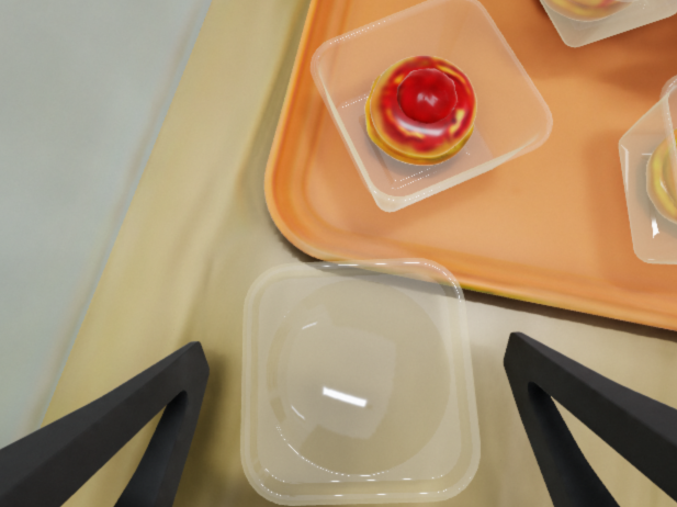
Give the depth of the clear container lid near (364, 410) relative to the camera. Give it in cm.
12.3
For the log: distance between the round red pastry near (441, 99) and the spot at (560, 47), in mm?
80
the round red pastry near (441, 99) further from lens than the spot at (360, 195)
no
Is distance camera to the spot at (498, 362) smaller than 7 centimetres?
no
